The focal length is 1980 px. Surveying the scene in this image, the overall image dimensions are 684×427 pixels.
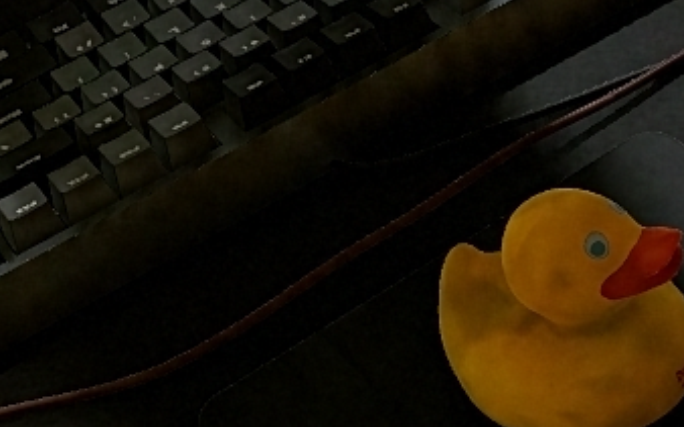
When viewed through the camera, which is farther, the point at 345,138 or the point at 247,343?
the point at 345,138

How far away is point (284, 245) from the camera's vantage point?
0.655 meters

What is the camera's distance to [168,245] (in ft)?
2.166

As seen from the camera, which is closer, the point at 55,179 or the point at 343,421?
the point at 343,421

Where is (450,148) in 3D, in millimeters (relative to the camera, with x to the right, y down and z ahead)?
(37, -22, 669)

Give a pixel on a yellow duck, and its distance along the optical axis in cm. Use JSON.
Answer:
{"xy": [551, 373], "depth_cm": 53.4}

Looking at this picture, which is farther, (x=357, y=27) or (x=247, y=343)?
(x=357, y=27)

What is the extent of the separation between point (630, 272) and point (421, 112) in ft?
0.602

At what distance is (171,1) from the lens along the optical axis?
2.373ft

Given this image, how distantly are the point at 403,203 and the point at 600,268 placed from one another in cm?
15.1

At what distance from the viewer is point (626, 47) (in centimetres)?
68.9

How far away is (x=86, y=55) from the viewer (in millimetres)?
714

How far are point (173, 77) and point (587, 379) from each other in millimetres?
218

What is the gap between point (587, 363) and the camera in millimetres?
531

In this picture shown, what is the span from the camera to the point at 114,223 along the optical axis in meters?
0.645

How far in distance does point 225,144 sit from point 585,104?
12.3cm

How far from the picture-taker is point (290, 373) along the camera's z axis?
1.952ft

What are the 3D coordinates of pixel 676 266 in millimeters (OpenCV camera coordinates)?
(87, 14, 514)
